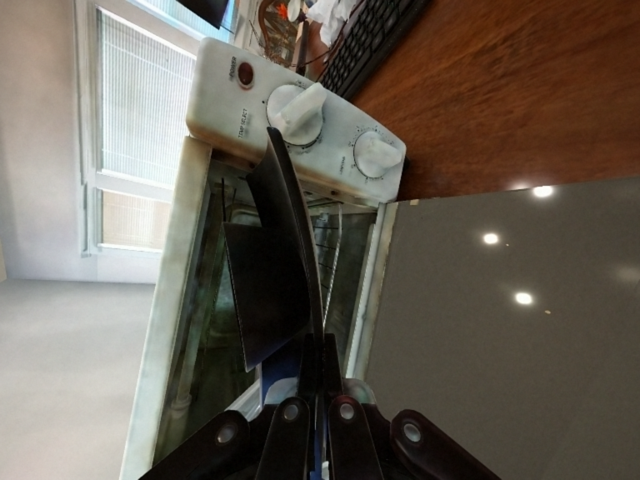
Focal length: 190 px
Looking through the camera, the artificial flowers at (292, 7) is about 25.9 in away.
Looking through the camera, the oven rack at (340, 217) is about 7.2 in away.
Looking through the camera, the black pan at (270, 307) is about 3.7 in away.
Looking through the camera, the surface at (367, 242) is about 7.8 in away.
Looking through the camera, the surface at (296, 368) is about 4.3 in away.
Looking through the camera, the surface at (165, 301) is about 4.7 in away.
